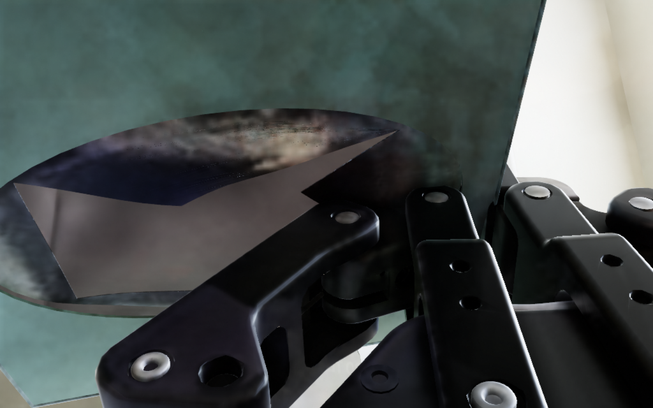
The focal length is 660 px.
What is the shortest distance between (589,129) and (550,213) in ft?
6.486

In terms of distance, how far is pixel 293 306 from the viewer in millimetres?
109

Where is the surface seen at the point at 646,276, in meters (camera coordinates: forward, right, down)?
(0.096, 0.047, 0.011)

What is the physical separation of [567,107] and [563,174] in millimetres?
211

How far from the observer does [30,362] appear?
148 millimetres

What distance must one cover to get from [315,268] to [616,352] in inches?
1.89

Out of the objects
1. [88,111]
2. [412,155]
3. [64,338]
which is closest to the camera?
[88,111]

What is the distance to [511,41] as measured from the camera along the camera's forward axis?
10.7 cm

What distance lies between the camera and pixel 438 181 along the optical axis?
13.0 cm

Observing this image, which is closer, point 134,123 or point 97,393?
point 134,123

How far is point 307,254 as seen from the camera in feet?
0.368

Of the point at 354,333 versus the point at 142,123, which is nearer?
the point at 142,123

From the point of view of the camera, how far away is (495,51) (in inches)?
4.26

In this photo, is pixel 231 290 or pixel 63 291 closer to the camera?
pixel 231 290

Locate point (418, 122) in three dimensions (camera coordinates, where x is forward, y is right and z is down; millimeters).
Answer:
(116, 16, -14)

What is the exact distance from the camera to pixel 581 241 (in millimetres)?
105

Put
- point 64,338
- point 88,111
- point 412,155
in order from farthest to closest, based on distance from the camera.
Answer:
point 64,338
point 412,155
point 88,111

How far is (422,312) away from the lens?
4.27 inches

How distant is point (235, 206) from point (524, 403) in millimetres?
138

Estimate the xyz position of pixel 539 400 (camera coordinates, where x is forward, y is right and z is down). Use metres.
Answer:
(0.076, 0.025, 0.023)

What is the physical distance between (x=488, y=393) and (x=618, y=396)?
0.020m

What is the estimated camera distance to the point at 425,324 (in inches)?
3.87
